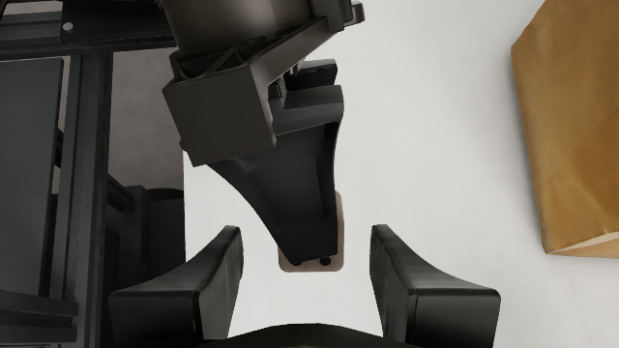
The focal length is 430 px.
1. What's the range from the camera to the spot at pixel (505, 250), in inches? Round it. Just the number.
14
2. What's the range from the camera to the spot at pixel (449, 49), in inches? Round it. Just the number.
17
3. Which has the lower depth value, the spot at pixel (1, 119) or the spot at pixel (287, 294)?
spot at pixel (287, 294)
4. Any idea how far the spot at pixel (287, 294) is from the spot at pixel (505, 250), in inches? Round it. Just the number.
7
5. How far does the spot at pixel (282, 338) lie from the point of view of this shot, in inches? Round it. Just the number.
4
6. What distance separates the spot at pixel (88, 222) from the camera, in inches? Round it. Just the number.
15
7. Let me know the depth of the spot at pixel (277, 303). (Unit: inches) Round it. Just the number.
13
